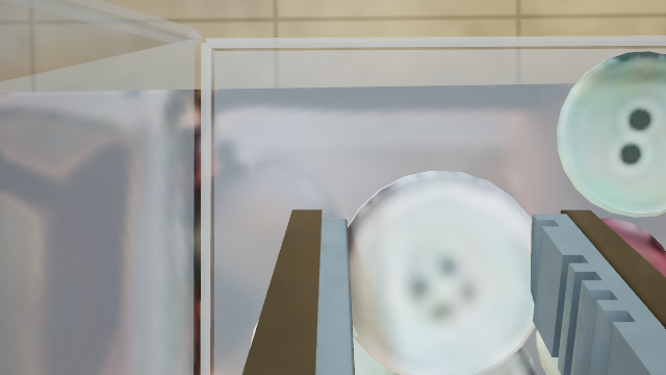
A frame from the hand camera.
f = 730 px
Input: distance from the point at (x=614, y=366) to the point at (x=363, y=264) (metres)? Number only.
Output: 0.034
Input: Compute the depth of the point at (x=510, y=266) in camera coordinates. (in metres) Number only.
Output: 0.088
Input: What depth would a depth sensor at the camera report for the point at (x=578, y=89) (metres)? Number only.
Output: 0.125
Input: distance camera the point at (x=613, y=153)
(in metres) Number only.
Output: 0.126
Input: does the point at (x=614, y=366) sit closer to the lens than the point at (x=381, y=311) does
Yes or no?
Output: Yes
Input: Can you estimate how far the point at (x=578, y=89) is from the point at (x=613, y=153) (metres)? Number only.
Output: 0.013
